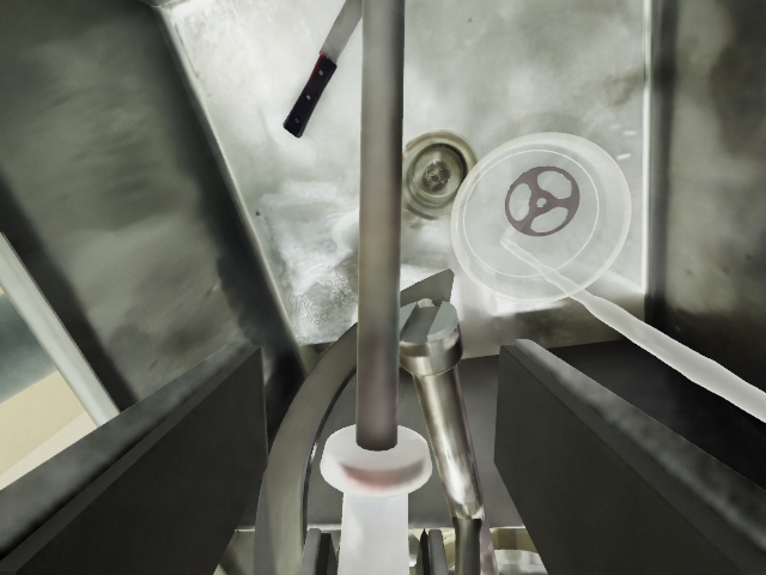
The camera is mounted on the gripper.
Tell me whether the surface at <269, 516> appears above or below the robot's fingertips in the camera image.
below
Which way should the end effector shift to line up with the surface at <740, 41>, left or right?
right
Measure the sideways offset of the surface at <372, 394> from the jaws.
left: 3 mm
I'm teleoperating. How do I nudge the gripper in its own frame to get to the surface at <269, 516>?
left: 89 mm / down: 183 mm / forward: 167 mm
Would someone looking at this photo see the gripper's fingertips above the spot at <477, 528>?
yes
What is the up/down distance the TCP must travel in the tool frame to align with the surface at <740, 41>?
up: 202 mm
